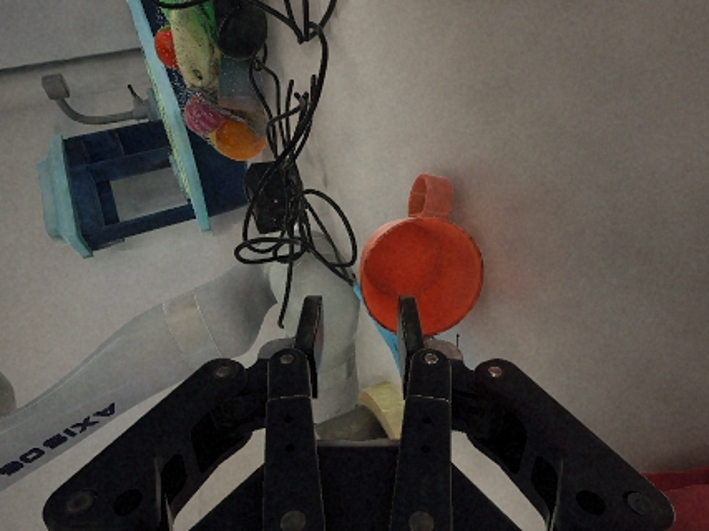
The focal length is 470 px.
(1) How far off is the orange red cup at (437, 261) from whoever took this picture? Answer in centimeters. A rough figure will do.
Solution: 26
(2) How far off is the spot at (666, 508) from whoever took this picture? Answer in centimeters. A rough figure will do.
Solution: 10
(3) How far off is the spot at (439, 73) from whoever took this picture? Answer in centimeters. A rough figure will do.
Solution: 21
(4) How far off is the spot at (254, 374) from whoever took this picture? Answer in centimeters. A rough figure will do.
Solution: 15
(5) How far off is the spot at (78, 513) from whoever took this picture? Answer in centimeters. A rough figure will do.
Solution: 10
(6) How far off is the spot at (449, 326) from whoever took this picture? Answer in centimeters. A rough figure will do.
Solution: 22
